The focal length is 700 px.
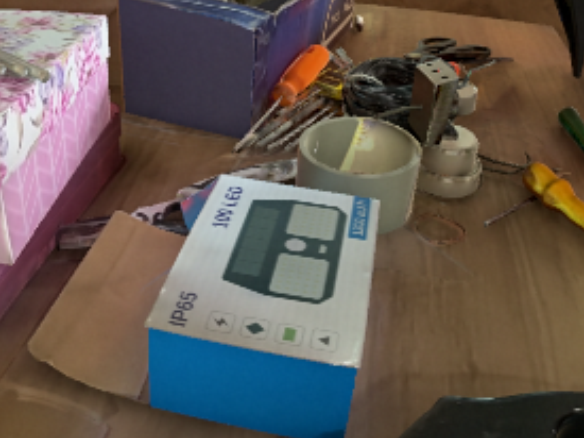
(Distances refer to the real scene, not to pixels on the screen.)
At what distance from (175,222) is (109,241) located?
5.7 centimetres

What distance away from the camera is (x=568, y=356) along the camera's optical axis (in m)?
0.390

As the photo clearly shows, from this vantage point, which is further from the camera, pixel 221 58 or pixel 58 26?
pixel 221 58

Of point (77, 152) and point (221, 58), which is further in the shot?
point (221, 58)

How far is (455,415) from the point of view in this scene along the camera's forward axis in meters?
0.269

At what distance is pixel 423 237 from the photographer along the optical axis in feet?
1.585

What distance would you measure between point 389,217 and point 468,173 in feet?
0.297

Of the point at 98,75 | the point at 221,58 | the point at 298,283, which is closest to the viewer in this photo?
the point at 298,283

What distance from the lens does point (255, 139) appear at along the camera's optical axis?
0.578 m

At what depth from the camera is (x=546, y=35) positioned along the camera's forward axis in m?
0.881

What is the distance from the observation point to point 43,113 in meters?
0.372

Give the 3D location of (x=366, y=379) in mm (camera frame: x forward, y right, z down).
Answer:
(373, 41, 88)

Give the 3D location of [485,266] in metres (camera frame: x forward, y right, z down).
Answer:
(0.460, 0.131, 0.034)

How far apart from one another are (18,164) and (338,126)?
0.253m

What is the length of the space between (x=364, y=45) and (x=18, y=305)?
1.750 feet

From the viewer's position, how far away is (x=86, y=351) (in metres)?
0.364

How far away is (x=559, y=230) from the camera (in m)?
0.499
